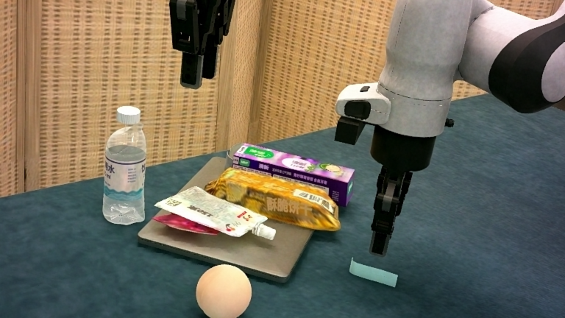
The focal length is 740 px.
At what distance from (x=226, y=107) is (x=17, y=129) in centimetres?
53.1

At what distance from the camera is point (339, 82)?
226.2 cm

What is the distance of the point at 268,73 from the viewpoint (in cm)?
242.2

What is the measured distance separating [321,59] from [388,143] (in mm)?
1433

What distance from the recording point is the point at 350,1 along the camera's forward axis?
2172 mm

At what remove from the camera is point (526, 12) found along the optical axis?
2.184 metres

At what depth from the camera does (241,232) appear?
0.977m

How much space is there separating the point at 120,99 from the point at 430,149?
1.094 metres

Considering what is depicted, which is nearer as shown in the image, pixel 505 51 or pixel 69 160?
pixel 505 51

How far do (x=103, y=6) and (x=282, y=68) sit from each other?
80.2cm

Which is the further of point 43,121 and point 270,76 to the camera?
point 270,76

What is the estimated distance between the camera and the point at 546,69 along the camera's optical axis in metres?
0.790

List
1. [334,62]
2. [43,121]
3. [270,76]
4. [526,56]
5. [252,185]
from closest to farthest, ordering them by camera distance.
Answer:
1. [526,56]
2. [252,185]
3. [43,121]
4. [334,62]
5. [270,76]

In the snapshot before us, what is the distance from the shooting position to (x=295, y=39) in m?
2.320

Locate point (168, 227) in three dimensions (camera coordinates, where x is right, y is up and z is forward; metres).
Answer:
(-0.155, -0.092, 1.005)

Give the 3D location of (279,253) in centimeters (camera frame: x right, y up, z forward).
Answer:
(-0.3, -12.5, 98.3)

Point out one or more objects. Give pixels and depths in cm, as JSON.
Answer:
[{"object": "pale curved strip", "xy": [379, 275], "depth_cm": 97.8}, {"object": "clear plastic water bottle", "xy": [123, 205], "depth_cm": 100.5}]

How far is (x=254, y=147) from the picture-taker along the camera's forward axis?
3.902 feet
